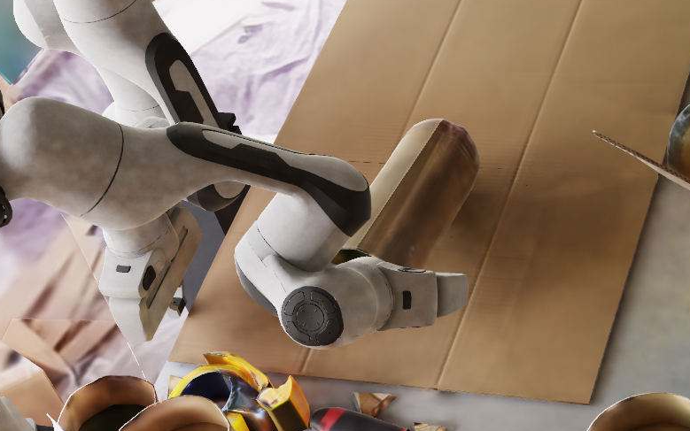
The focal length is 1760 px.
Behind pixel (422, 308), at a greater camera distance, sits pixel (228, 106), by 194 centimeters.
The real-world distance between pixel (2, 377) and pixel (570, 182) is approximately 127 centimeters.
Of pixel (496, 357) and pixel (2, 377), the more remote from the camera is pixel (2, 377).
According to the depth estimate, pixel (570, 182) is 241 centimeters from the camera.
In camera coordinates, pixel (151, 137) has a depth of 187 centimeters.
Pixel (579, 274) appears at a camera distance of 229 centimeters.
